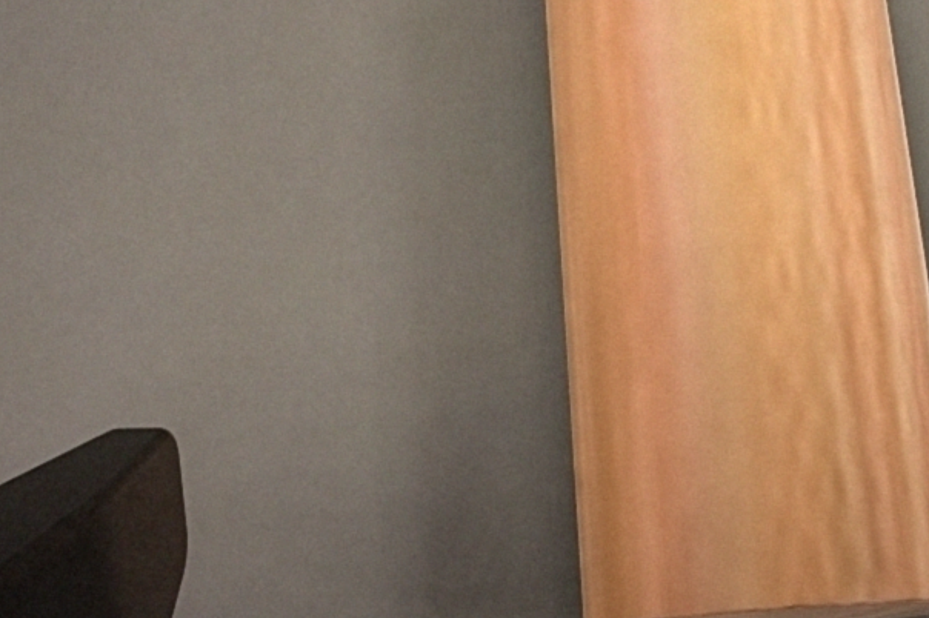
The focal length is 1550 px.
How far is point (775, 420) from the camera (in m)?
0.159
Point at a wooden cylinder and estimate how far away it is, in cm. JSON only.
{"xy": [809, 466], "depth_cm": 15.7}
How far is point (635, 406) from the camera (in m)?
0.165
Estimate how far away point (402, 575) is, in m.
0.190
